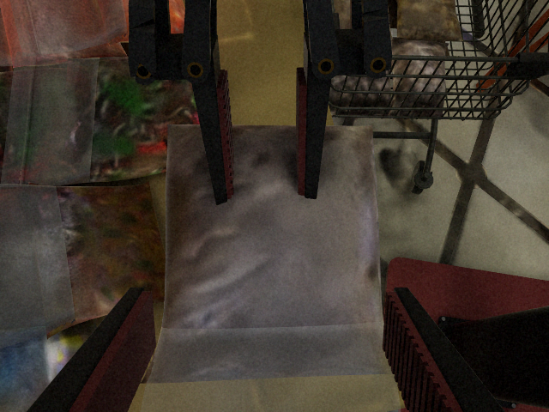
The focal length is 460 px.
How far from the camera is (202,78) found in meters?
0.175

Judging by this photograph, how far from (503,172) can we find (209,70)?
1.384 m

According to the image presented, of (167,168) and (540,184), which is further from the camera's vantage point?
(540,184)

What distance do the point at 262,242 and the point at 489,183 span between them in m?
1.313

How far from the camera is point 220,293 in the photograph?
0.688 feet

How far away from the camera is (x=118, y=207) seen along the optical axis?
1.323 ft

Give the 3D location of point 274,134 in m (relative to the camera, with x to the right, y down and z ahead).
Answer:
(0.000, -0.036, 0.235)

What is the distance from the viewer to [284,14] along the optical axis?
1.698ft

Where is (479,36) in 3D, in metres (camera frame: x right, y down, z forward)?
(0.454, -0.376, 1.026)

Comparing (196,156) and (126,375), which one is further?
(196,156)

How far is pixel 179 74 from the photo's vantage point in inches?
7.04

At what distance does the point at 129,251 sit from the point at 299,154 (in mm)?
236

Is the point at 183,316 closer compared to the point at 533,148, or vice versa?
the point at 183,316

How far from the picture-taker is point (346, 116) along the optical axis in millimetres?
876

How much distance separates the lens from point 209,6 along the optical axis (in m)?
0.160

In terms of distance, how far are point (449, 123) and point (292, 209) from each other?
134.1cm

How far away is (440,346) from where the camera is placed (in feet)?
0.396
